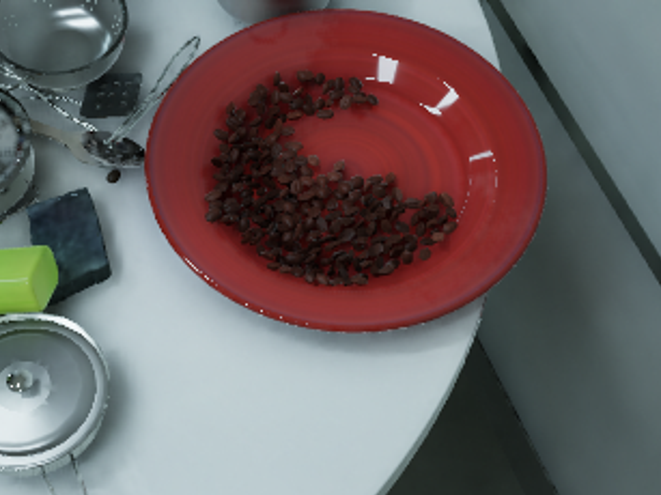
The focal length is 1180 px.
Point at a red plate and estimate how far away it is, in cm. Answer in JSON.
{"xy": [440, 121], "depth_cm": 81.0}
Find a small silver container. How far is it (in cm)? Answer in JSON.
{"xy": [91, 29], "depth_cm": 83.9}
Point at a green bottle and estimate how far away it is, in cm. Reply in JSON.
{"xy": [35, 280], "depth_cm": 68.9}
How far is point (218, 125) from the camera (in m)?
0.797
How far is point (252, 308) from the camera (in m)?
0.710
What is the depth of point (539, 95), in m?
1.084
